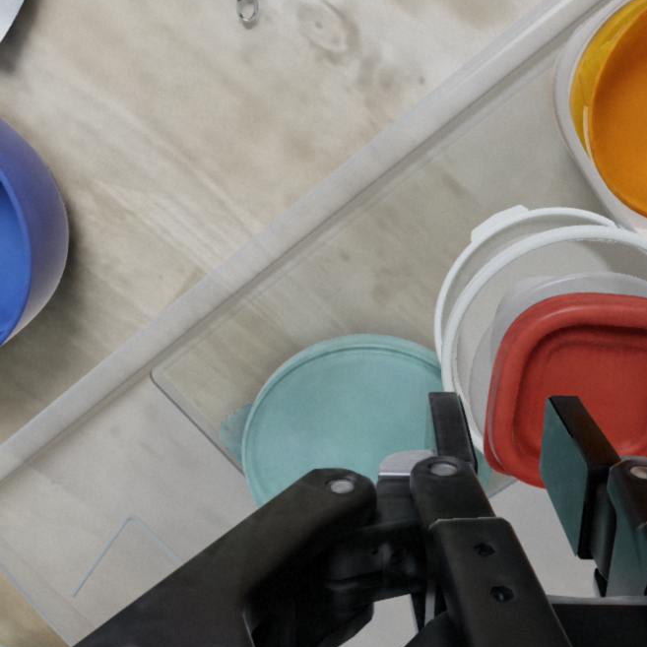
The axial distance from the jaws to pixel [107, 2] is 14.0 cm.
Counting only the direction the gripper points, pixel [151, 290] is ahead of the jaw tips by 14.3 cm.
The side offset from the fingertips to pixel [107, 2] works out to 13.4 cm left.
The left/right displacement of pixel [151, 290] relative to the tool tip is 13.1 cm left.
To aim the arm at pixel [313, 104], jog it 5.7 cm left and 7.7 cm up.
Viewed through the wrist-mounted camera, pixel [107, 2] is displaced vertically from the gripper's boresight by 11.3 cm up.
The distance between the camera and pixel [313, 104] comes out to 27.5 cm.
